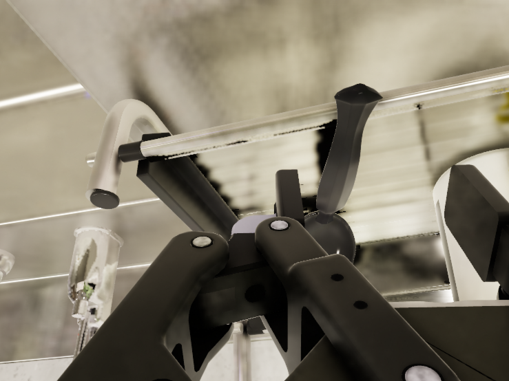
Input: Is the gripper pointing at the spot at pixel (x=201, y=27) tightly enough, meaning within 4.4 cm? Reply YES or NO.
Output: NO
Input: Camera view: the small water tap located at (x=84, y=292) left or right of the gripper?
Output: To line up with the small water tap located at (x=84, y=292), the gripper must shift left.
Input: Under 10 cm from my fingertips to the black spoon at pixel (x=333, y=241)? Reply YES or NO.
Output: NO
Input: Gripper needs to face the spot at pixel (x=51, y=31). What's the shift across and up/down?
Output: For the TCP to aim directly at the spot at pixel (x=51, y=31), the required in-plane correction is 16.0 cm left and 3.1 cm up.
